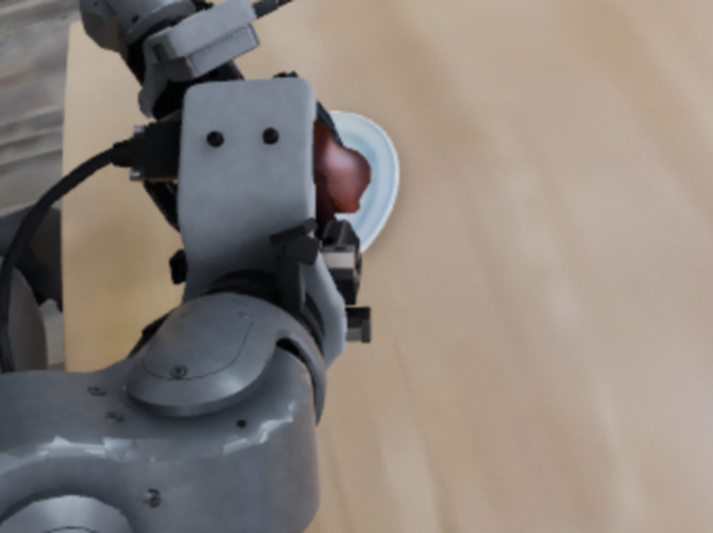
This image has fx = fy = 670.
> Depth estimate for point (220, 333), please. In centimetres, please. Round it. Don't use digits.
Eighteen centimetres.
> distance camera point (605, 377)
In centimetres, please. Round it. Don't use digits.
Forty-five centimetres.
> Report the depth value at point (484, 151). In centimetres, please. Round it. Don't use digits.
Fifty-five centimetres.
> Based on this photo, what's the distance between point (605, 377) and point (417, 205) (centimetres)? Round it. Don't use digits.
Nineteen centimetres.
> what is distance of point (82, 120) to the camera
In centimetres, please. Round it. Don't use digits.
Fifty-eight centimetres.
> Depth difference? point (659, 281) vs. point (295, 122). In centimetres, please. Round it. Don't use digits.
Twenty-six centimetres.
